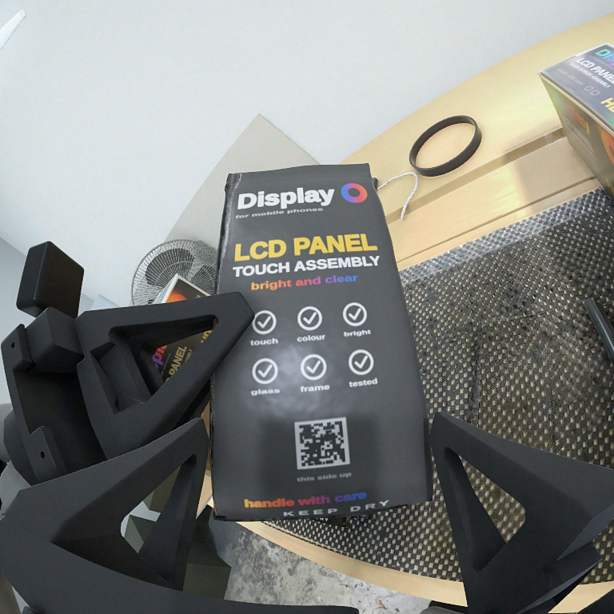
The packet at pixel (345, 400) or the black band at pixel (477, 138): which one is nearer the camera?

the packet

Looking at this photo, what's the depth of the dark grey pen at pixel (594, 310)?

approximately 15.1 centimeters

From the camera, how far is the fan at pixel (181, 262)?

approximately 113.4 centimeters

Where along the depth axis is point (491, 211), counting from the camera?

approximately 29.1 centimeters

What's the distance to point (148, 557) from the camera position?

approximately 6.4 centimeters

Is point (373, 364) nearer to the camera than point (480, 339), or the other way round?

point (373, 364)

